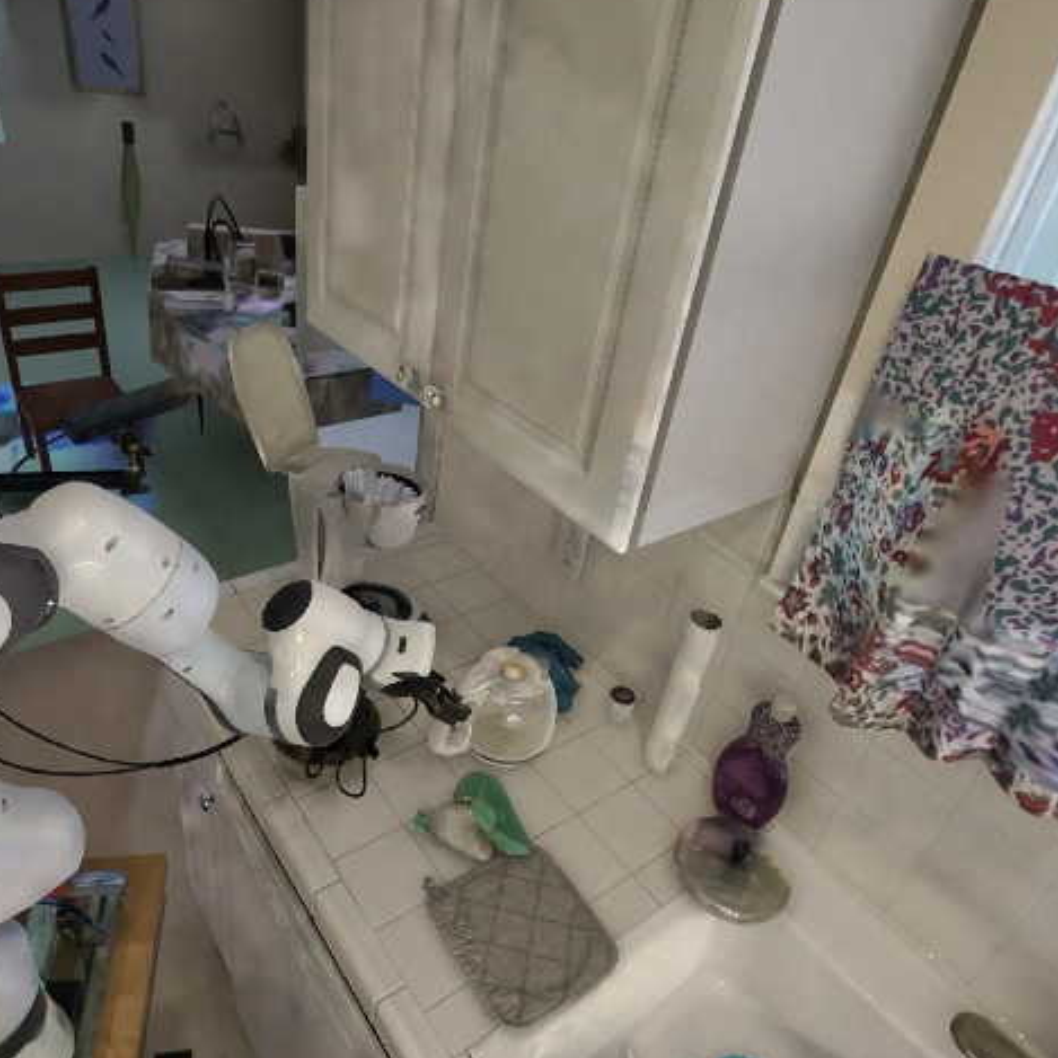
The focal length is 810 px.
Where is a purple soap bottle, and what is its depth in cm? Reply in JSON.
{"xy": [763, 795], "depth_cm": 111.8}
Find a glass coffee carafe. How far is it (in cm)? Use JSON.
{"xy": [517, 704], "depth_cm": 116.0}
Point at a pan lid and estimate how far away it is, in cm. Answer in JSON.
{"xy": [743, 874], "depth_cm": 107.4}
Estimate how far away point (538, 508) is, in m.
1.471
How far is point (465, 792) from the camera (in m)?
1.158
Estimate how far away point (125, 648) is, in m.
2.653
